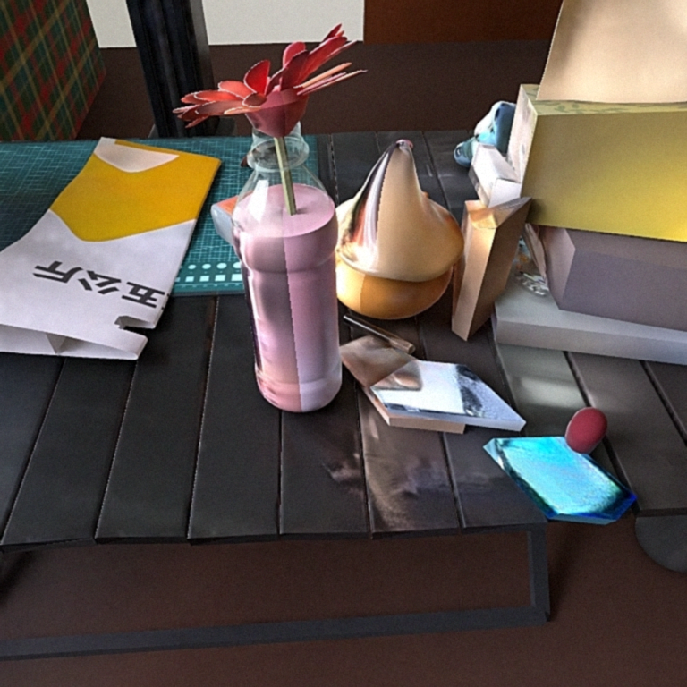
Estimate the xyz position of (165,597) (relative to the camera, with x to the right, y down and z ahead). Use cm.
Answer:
(-24.1, 34.5, 80.8)

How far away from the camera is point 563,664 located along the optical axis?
0.752 metres

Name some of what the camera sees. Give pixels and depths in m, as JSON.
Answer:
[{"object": "glossy cream teardrop ornament", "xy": [381, 222], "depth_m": 0.442}, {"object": "small white packet", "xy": [444, 401], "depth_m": 0.427}, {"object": "tan carton", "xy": [483, 276], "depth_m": 0.446}, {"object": "gerbera flower", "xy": [275, 119], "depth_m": 0.294}, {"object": "flat grey slab", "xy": [528, 313], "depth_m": 0.482}, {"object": "pink bottle", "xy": [294, 200], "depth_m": 0.321}]

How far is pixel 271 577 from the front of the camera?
82.7 centimetres

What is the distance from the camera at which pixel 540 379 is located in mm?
468

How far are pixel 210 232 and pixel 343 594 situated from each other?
518 mm

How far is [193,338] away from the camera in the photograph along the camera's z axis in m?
0.499

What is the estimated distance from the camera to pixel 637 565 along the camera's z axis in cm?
84.0

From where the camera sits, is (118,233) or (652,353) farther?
(118,233)

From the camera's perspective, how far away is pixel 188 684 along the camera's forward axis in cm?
73.5

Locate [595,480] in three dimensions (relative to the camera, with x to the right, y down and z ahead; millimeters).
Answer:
(166, 90, 393)

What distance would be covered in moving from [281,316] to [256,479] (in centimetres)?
11.7

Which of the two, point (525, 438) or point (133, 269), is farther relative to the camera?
point (133, 269)

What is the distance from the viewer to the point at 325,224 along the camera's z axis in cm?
33.3

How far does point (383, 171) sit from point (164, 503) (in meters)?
0.278

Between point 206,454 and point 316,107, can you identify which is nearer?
point 206,454

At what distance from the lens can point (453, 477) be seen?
0.408 meters

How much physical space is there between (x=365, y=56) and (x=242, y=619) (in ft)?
6.377
